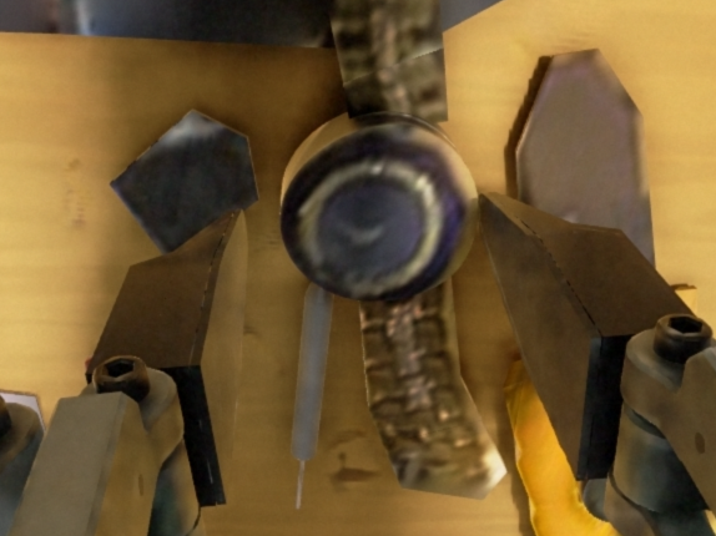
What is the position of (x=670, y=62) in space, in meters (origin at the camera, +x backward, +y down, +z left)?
(-0.144, -0.037, -0.056)

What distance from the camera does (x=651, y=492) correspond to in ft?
0.264

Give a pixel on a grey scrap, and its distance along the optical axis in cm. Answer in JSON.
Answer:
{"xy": [180, 187], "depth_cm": 14.6}

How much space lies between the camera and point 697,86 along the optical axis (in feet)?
0.479

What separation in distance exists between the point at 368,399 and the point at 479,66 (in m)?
0.072

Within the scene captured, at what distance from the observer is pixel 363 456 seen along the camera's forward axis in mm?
181

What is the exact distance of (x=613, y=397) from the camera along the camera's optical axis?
0.088 m

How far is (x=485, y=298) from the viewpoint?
16.3 centimetres

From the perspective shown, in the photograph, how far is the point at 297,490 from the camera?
179 millimetres

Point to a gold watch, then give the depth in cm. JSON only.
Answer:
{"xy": [363, 239], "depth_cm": 14.0}

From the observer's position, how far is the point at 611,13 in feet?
0.456

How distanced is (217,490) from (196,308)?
0.86 inches

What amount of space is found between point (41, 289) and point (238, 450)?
5.7cm

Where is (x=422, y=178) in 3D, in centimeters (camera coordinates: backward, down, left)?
(-13.5, -1.5, -1.1)

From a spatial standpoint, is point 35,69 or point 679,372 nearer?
point 679,372

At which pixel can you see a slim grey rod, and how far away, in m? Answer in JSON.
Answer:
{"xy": [308, 368], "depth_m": 0.161}

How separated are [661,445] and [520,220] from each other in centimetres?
4.7

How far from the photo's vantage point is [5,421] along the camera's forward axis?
2.81 inches

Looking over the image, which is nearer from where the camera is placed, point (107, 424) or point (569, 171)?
point (107, 424)

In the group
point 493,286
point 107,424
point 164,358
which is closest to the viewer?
point 107,424
